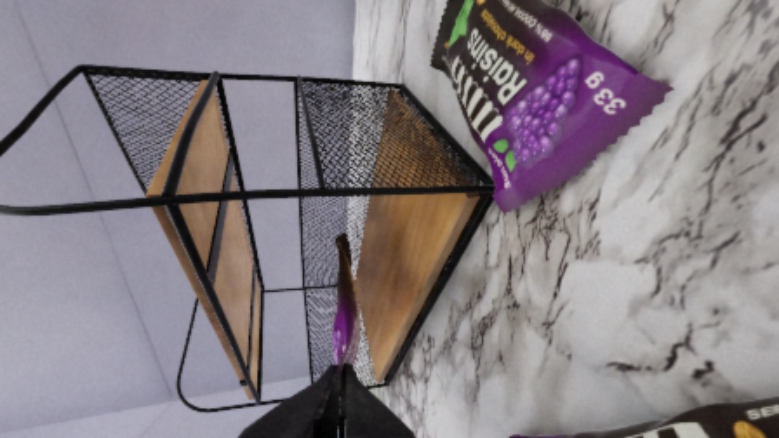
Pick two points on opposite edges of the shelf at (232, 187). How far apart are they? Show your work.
Physical span ≈ 33.7 cm
Edges: (99, 66), (409, 349)
Span in pixels = √((409 - 99)² + (349 - 66)²) = 420 px
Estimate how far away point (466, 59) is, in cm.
14.6
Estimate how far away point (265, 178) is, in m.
0.490
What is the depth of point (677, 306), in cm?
8.4
